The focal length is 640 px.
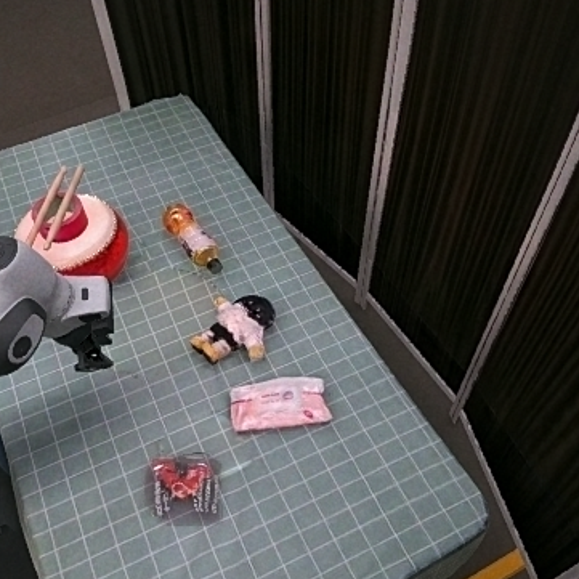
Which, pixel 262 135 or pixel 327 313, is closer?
pixel 327 313

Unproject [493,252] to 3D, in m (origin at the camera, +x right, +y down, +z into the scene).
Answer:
(0.471, -0.084, 1.483)

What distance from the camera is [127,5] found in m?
1.843

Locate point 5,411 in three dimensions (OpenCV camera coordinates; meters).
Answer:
(-0.547, 0.235, 1.218)

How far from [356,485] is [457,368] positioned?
2.721 feet

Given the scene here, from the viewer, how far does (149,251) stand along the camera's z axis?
4.818 ft

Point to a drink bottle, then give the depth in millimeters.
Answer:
(207, 251), 1392 millimeters

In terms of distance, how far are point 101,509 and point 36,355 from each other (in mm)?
372

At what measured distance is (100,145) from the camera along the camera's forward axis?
1.705m

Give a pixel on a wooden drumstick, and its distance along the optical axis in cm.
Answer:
(79, 172), 135.3 cm

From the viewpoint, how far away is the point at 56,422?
3.941ft

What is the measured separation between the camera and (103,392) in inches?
48.84

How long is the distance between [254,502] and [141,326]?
0.453m

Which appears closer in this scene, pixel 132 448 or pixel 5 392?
pixel 132 448

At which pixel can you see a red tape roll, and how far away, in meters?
[77, 210], 1.301 meters

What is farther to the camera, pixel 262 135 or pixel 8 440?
pixel 262 135

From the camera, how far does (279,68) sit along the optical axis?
1921mm

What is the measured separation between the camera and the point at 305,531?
3.500ft

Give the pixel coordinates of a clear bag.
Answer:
(198,493)

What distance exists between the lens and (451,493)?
110.4 centimetres

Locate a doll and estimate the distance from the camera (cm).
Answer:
(238,323), 128.5 cm

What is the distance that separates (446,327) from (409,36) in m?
0.788
